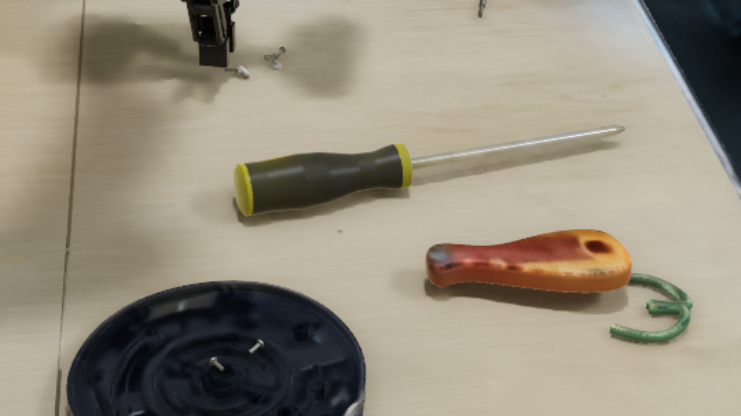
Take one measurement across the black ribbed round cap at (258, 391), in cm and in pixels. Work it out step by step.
Physical size ≈ 14.4 cm
Opposite edges: (65, 391), (365, 391)
Apparent size = 365 - 65 = 300 px
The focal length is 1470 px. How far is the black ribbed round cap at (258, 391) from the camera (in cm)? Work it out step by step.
Depth = focal length · physical size / apparent size = 1470 · 14.4 / 300 = 70.6 cm
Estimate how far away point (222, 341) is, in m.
0.752
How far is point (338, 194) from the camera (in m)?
0.860
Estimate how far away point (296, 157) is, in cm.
85.4
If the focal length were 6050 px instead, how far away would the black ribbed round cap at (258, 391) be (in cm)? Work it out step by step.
Depth = focal length · physical size / apparent size = 6050 · 14.4 / 300 = 290.4 cm
